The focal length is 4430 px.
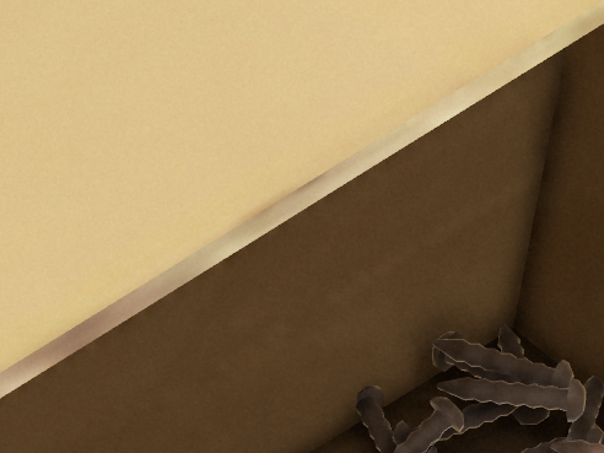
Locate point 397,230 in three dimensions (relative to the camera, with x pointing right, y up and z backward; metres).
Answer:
(0.011, 0.000, -0.510)

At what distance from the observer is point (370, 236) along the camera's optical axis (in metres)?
0.51

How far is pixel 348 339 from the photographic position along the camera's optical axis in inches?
20.26

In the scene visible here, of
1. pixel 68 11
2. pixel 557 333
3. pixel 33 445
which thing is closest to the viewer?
pixel 68 11

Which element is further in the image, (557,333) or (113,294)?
(557,333)

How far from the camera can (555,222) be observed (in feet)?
1.72

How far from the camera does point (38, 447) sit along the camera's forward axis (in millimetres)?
485

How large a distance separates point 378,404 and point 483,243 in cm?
2.3

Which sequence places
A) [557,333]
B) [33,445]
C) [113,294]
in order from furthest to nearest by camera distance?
[557,333], [33,445], [113,294]

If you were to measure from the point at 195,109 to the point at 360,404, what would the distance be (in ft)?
0.48

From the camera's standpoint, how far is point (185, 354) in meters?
0.49

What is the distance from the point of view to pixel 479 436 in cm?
52.4

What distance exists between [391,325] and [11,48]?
0.458ft

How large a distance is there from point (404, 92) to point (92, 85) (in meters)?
0.03

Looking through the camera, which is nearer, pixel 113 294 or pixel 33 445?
pixel 113 294

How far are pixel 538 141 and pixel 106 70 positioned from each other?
0.14m

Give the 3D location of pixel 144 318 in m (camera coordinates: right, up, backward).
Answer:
(-0.017, -0.010, -0.486)

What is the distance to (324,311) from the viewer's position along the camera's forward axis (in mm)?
508

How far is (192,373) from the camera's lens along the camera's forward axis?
19.57 inches

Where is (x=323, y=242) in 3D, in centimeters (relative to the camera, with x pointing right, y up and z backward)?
(0.2, -0.2, -50.1)

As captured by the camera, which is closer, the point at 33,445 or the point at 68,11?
the point at 68,11

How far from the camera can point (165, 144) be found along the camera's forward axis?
37.7 cm

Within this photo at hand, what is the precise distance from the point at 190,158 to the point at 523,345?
0.17 meters
